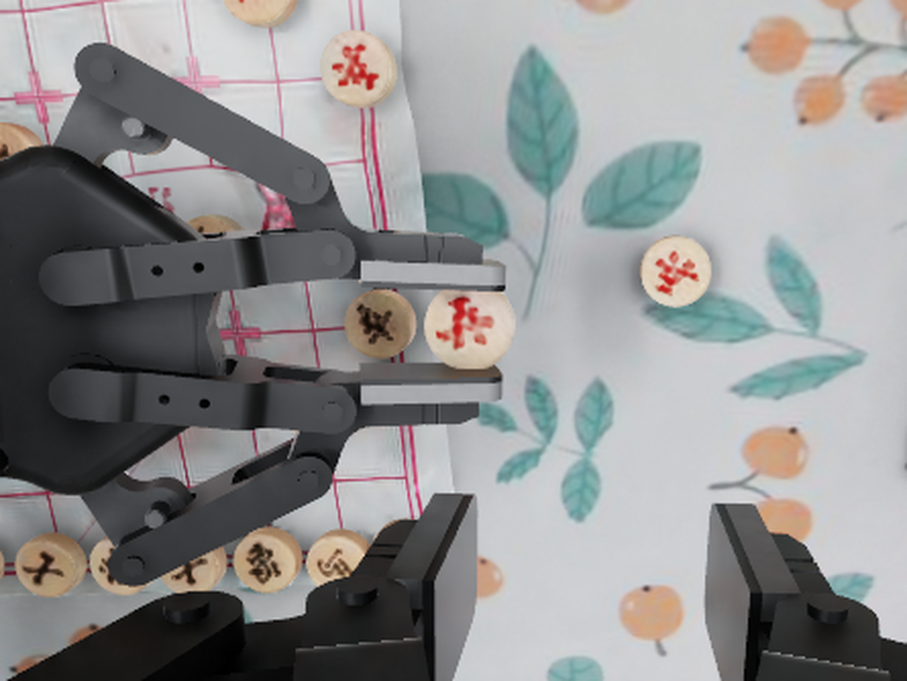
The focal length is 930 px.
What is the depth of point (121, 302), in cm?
21.9
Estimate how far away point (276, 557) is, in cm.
35.6
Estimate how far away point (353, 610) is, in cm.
10.8
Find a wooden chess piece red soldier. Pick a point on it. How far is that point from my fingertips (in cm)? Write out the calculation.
Where the fingertips would meet: at (591, 565), depth: about 15.2 cm
Wooden chess piece red soldier: at (484, 339), depth: about 25.4 cm
Forward = object depth - fingertip depth = 25.4 - 15.2 = 10.2 cm
Right of the fingertips: about -2.9 cm
Down from the fingertips: about -4.3 cm
Straight-line distance = sqrt(forward^2 + right^2 + down^2) = sqrt(10.2^2 + (-2.9)^2 + (-4.3)^2) = 11.4 cm
